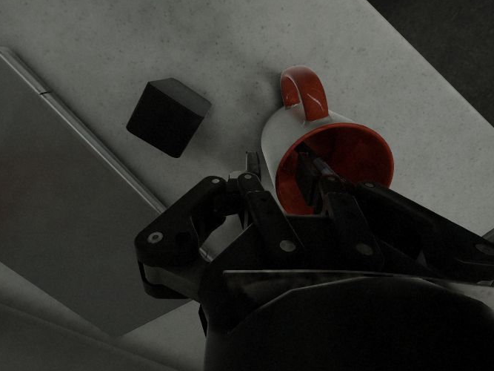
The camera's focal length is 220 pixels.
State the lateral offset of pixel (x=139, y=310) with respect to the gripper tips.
17.4 centimeters to the left

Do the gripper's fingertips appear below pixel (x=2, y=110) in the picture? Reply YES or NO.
YES

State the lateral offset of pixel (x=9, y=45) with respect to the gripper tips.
25.1 centimeters to the left

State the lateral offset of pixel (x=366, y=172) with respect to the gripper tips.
7.5 centimeters to the right

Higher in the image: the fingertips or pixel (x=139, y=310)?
the fingertips

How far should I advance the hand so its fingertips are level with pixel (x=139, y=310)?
4.8 centimeters

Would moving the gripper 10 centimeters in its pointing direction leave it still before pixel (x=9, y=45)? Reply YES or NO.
NO

